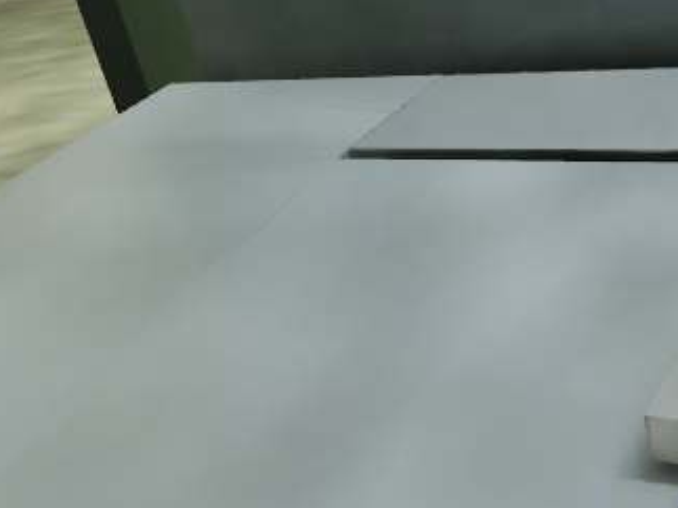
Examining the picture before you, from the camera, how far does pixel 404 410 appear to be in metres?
0.627

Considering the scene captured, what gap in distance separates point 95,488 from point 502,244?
28.8 cm

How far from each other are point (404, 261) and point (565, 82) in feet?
0.965

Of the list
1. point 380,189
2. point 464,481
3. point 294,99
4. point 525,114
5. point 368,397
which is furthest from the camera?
point 294,99

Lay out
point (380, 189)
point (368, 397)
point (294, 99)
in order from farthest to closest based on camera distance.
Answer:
point (294, 99) > point (380, 189) > point (368, 397)

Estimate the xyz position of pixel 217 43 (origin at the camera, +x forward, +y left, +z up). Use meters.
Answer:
(1.272, 0.123, 0.214)

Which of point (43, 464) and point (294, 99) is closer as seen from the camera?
point (43, 464)

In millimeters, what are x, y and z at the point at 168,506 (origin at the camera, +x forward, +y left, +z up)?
(607, 83, -123)

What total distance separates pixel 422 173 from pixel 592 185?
14.3 centimetres

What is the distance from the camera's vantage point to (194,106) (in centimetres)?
119.8

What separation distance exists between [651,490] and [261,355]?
0.271 m

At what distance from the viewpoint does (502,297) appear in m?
0.706

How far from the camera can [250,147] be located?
1.048 metres

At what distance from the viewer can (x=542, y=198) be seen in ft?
2.659

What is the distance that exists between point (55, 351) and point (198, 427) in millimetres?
168

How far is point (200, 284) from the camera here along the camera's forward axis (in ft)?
2.720

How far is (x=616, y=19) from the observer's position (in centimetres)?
100.9

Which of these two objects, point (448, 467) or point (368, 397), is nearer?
point (448, 467)

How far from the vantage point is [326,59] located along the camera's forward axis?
1.203 metres

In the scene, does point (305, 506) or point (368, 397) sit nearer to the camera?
point (305, 506)

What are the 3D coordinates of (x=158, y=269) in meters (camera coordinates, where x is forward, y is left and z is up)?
(0.869, 0.125, -0.011)

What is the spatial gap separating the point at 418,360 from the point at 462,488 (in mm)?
122

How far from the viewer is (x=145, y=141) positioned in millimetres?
1137
